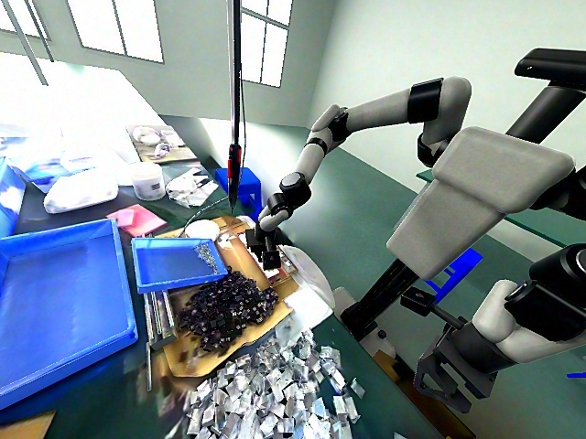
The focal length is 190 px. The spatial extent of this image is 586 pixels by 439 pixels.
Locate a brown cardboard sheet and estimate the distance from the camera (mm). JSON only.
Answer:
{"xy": [240, 262], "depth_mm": 641}

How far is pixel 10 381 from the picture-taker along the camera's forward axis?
0.340 meters

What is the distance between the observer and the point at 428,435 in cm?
40.8

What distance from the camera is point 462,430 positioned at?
0.698 metres

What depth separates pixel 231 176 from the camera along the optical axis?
0.690m

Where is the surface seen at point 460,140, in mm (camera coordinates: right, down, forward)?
(384, -182, 437)

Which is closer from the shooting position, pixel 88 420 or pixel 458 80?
pixel 88 420

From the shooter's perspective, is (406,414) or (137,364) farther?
(406,414)

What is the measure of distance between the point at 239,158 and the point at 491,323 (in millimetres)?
704

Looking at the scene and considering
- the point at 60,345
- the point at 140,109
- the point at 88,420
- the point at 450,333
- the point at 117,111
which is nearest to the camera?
the point at 450,333

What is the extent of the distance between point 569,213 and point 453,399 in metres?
0.413

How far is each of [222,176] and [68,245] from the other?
3.676ft

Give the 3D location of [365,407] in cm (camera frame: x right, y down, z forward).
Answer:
(16.1, 41.6, 42.2)

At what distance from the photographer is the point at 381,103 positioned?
1.613 feet

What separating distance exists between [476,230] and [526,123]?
23.6cm

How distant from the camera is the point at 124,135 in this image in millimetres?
1078

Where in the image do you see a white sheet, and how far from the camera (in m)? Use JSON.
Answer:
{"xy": [310, 314], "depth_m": 0.556}

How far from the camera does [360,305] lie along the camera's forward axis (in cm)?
98.3

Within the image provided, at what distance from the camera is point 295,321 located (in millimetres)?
531
